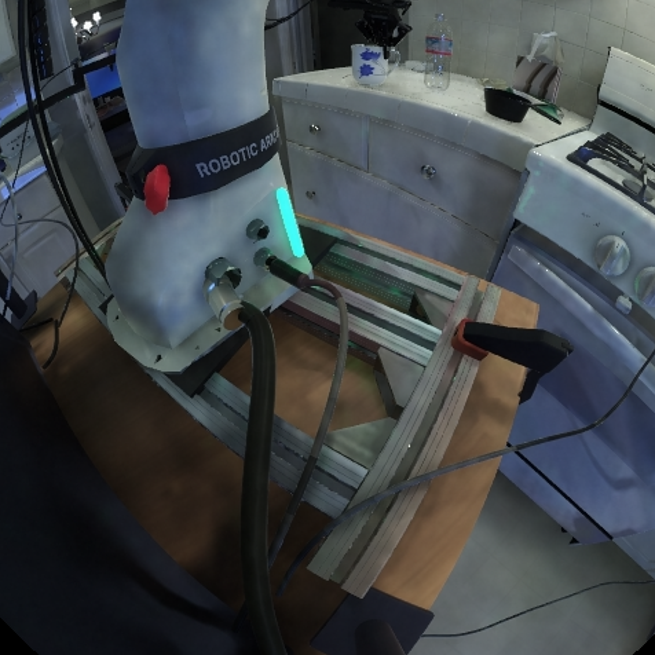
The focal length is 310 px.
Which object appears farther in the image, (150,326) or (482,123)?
(482,123)

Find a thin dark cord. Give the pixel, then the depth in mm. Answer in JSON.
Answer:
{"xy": [280, 535], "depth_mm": 148}

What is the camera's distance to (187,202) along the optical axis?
19.2 centimetres

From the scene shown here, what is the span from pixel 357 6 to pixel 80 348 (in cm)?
68.0

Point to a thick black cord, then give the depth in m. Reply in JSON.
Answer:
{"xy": [270, 636], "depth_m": 0.111}

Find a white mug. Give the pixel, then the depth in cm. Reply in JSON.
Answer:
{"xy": [363, 69], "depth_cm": 52.9}

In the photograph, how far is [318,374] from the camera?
0.265 metres

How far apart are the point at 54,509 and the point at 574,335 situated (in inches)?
25.14

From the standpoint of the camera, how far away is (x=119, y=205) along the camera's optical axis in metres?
1.435

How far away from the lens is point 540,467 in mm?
615

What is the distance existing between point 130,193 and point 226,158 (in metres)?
0.305

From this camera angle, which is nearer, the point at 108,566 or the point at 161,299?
the point at 108,566

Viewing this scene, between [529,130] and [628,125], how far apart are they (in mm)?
475

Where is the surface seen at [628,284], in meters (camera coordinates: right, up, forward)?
(0.407, 0.051, 0.284)

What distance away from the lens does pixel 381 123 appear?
565mm

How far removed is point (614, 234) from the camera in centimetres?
28.0

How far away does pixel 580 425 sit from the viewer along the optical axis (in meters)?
0.464

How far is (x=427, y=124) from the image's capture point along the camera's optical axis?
0.468m

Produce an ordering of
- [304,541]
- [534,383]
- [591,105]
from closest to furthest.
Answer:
[304,541], [534,383], [591,105]

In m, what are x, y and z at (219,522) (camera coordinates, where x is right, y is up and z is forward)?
(-0.079, -0.143, 0.192)
